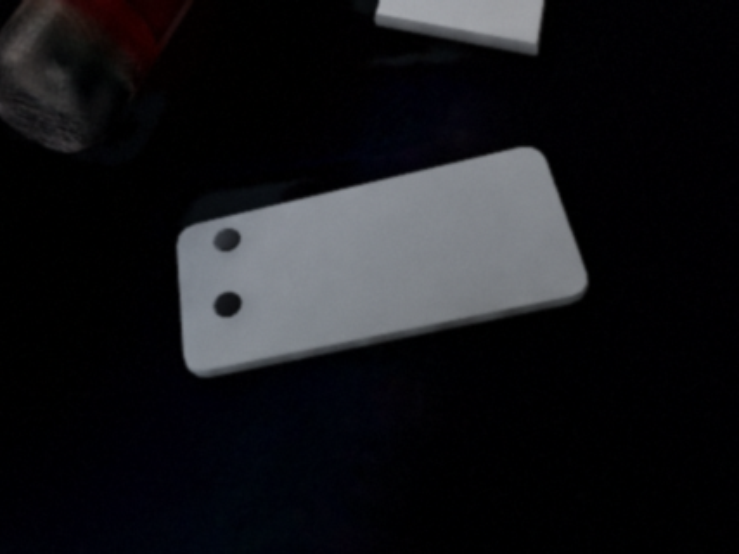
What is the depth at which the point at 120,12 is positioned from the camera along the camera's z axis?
13.95 inches

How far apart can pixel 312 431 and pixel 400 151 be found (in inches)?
5.47

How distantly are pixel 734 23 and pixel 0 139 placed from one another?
370 mm

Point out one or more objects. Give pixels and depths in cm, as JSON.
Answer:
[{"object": "white rounded rectangular slab", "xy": [452, 238], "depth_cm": 32.1}]

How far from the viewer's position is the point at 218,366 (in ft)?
0.992

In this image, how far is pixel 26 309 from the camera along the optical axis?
1.116 ft

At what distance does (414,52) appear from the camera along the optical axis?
38.7 centimetres

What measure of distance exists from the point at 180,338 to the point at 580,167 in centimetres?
19.0

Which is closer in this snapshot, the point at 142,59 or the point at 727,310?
the point at 727,310

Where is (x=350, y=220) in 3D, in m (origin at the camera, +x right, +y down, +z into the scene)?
(-0.008, -0.024, 0.330)

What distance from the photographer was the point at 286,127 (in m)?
0.375

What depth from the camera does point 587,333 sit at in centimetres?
30.8

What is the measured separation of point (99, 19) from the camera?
348mm

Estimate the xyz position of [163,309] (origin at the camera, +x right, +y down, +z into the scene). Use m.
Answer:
(-0.088, 0.014, 0.332)

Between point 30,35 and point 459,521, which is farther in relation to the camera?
point 30,35

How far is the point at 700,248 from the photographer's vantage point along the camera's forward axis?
0.323 meters

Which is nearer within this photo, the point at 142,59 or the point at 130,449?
the point at 130,449

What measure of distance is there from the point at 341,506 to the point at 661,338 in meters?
0.141
